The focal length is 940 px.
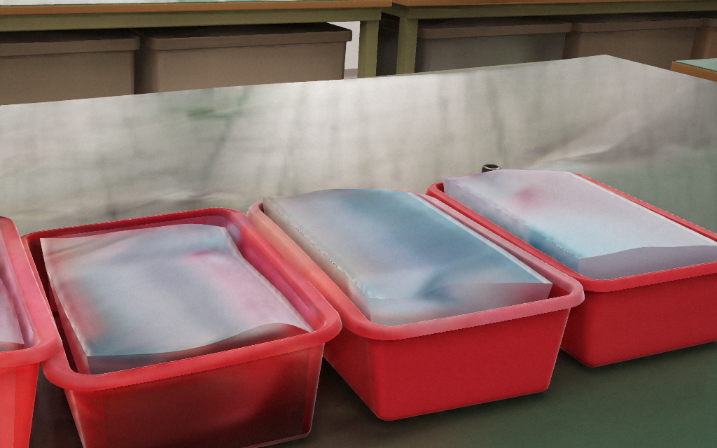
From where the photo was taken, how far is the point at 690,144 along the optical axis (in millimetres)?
1188

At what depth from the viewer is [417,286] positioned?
0.540 meters

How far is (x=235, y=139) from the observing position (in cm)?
110.0

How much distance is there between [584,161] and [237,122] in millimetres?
428

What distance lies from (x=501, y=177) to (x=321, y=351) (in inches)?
11.60

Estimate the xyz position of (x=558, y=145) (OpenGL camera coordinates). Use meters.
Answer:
(0.246, 0.097, -1.152)

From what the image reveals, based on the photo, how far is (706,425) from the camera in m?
0.556

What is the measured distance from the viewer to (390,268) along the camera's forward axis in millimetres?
562

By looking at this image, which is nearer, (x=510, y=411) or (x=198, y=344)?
(x=198, y=344)

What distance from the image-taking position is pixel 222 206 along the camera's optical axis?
2.879ft

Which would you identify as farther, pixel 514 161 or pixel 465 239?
pixel 514 161

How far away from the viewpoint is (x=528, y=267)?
593mm

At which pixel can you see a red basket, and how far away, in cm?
[411, 368], 52.4 cm

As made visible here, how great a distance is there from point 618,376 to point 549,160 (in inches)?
20.07

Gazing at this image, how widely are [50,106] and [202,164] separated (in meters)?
0.321

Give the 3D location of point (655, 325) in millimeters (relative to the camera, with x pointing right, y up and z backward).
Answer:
(197, -67, -622)

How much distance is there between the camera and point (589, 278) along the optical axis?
58.7 centimetres
